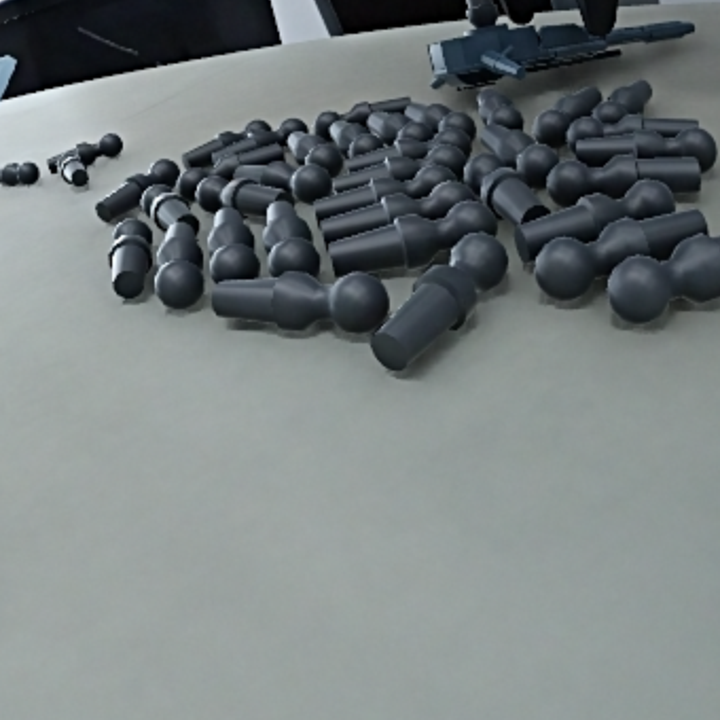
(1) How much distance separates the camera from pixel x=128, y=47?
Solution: approx. 65.3 cm
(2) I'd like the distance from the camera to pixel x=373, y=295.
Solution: approx. 7.5 cm
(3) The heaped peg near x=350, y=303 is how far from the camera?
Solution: approx. 7.5 cm
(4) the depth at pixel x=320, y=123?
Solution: approx. 14.0 cm
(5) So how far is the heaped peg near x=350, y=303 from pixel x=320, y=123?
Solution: approx. 7.9 cm
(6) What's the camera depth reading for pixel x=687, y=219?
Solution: approx. 7.4 cm
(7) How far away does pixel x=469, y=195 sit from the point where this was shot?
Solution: approx. 9.3 cm
